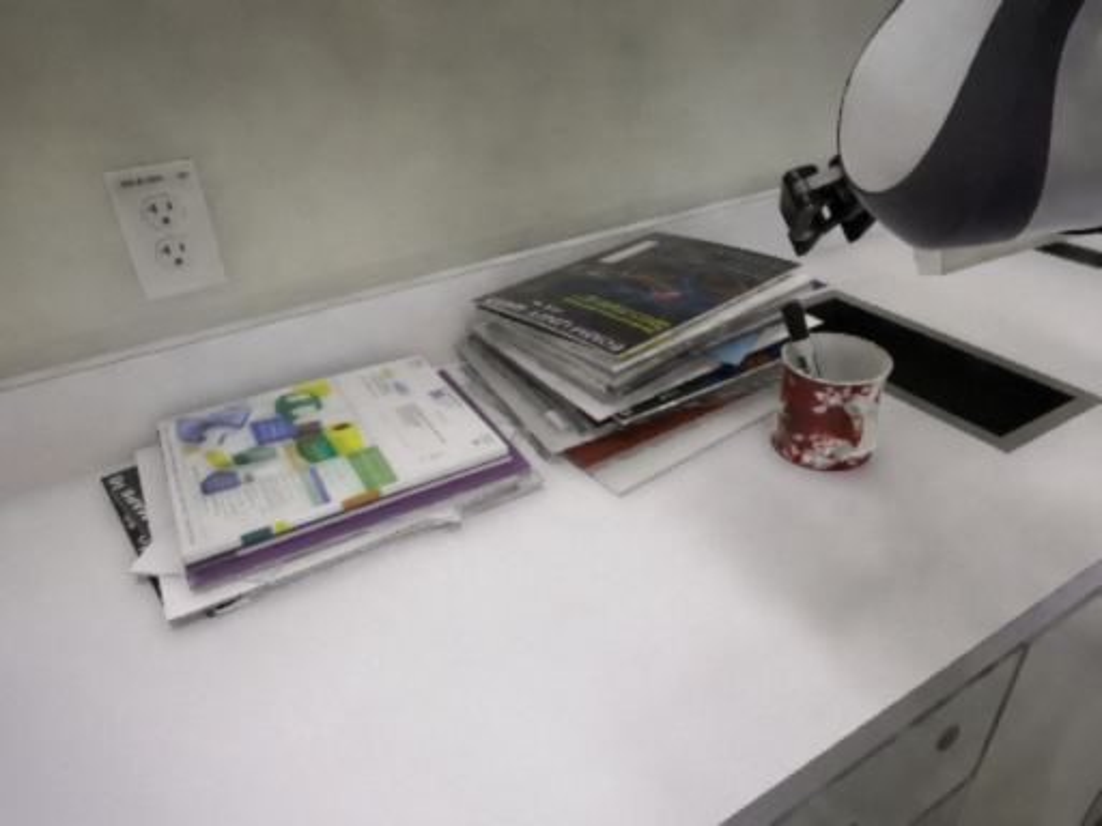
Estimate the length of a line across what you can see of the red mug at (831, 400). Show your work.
Actual span ~ 13.0 cm
Edge pixels: (822, 471), (840, 333)
Span in pixels = sqrt((840 - 822)**2 + (471 - 333)**2) = 139 px
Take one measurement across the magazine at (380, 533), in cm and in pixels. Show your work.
Actual span ~ 20.3 cm
Edge pixels: (277, 573), (518, 480)
Span in pixels = sqrt((518 - 277)**2 + (573 - 480)**2) = 258 px
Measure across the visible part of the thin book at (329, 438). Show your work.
Actual span ~ 26.0 cm
Edge pixels: (170, 493), (458, 395)
Span in pixels = sqrt((458 - 170)**2 + (493 - 395)**2) = 304 px
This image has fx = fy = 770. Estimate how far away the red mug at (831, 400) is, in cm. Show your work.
Depth = focal length * actual span / span in pixels = 770 * 13.0 / 139 = 72.0 cm
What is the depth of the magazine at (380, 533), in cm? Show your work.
Depth = focal length * actual span / span in pixels = 770 * 20.3 / 258 = 60.6 cm
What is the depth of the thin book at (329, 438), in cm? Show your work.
Depth = focal length * actual span / span in pixels = 770 * 26.0 / 304 = 65.9 cm
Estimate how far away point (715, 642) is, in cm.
52.8
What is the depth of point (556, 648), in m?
0.53
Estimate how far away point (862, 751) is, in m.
0.49
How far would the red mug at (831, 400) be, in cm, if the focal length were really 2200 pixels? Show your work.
Depth = focal length * actual span / span in pixels = 2200 * 13.0 / 139 = 205.8 cm
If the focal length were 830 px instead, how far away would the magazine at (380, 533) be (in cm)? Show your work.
Depth = focal length * actual span / span in pixels = 830 * 20.3 / 258 = 65.3 cm
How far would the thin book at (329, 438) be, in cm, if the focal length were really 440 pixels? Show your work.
Depth = focal length * actual span / span in pixels = 440 * 26.0 / 304 = 37.6 cm
